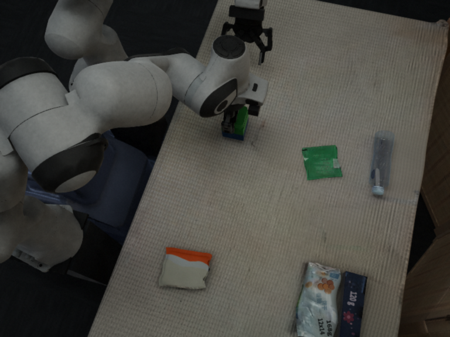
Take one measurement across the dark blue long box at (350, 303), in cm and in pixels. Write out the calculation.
Actual size: about 5.6 cm
Opposite edges: (339, 303), (363, 305)
Apparent size = sqrt((363 - 339)^2 + (305 - 303)^2) = 24 px
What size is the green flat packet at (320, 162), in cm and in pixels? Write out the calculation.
Actual size: about 9.6 cm
Opposite edges: (304, 164), (338, 160)
Apparent size = sqrt((338 - 304)^2 + (164 - 160)^2) = 34 px
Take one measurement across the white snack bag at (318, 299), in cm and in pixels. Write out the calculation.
Actual size: about 9.3 cm
Opposite edges: (298, 298), (336, 301)
Apparent size = sqrt((336 - 298)^2 + (301 - 298)^2) = 38 px
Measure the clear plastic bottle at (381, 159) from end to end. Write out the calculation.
Actual size: about 16.0 cm
Opposite edges: (378, 186), (385, 130)
Apparent size = sqrt((385 - 378)^2 + (186 - 130)^2) = 56 px
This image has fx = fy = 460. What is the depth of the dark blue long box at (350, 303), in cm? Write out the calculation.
Distance = focal length * actual size / apparent size = 460 * 5.6 / 24 = 107.3 cm
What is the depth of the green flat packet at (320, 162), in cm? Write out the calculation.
Distance = focal length * actual size / apparent size = 460 * 9.6 / 34 = 129.9 cm
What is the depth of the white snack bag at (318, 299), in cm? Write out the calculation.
Distance = focal length * actual size / apparent size = 460 * 9.3 / 38 = 112.6 cm
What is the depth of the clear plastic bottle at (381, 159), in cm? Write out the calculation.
Distance = focal length * actual size / apparent size = 460 * 16.0 / 56 = 131.4 cm
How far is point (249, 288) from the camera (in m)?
1.175
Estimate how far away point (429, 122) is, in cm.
131.8
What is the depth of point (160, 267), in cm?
120.6
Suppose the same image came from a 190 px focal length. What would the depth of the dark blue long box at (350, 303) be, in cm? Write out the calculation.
Distance = focal length * actual size / apparent size = 190 * 5.6 / 24 = 44.3 cm
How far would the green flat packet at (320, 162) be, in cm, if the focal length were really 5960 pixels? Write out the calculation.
Distance = focal length * actual size / apparent size = 5960 * 9.6 / 34 = 1682.8 cm
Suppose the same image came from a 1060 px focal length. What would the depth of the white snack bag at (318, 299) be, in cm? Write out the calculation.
Distance = focal length * actual size / apparent size = 1060 * 9.3 / 38 = 259.4 cm
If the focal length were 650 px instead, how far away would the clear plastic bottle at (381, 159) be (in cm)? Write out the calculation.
Distance = focal length * actual size / apparent size = 650 * 16.0 / 56 = 185.7 cm
